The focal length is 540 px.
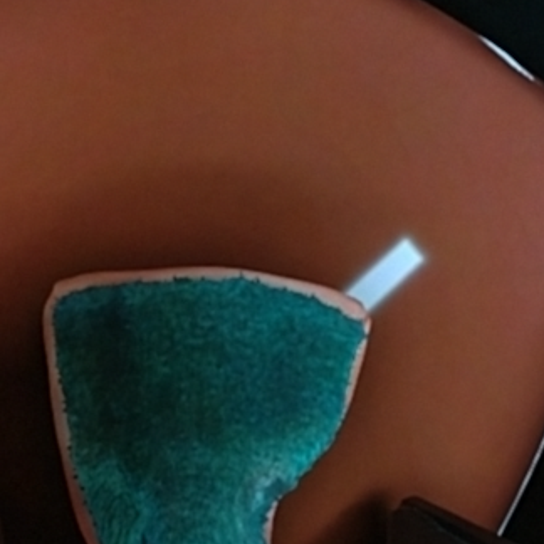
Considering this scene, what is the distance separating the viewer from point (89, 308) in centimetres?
7.8

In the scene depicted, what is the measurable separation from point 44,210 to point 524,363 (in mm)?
103

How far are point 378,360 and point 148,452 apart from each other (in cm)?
4.9

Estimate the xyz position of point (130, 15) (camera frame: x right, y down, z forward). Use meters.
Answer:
(-0.029, -0.058, 0.109)

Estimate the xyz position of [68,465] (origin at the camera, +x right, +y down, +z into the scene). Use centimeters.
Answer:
(-3.2, 3.0, 7.7)

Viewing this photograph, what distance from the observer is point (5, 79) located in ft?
0.333

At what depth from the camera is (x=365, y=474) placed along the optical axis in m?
0.097

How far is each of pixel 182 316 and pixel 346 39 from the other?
7.7 centimetres

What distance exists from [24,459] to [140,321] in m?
0.039

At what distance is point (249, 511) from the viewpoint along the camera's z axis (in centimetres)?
7.7

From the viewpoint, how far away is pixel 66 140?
0.330 ft

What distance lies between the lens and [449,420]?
0.101 meters

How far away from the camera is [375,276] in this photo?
10.5cm

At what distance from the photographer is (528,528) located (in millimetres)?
93

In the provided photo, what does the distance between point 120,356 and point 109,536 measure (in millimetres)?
28

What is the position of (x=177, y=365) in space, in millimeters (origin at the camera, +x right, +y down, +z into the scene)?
(-14, 13, 76)

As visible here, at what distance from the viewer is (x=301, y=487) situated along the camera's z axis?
94 millimetres

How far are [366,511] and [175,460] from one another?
44mm
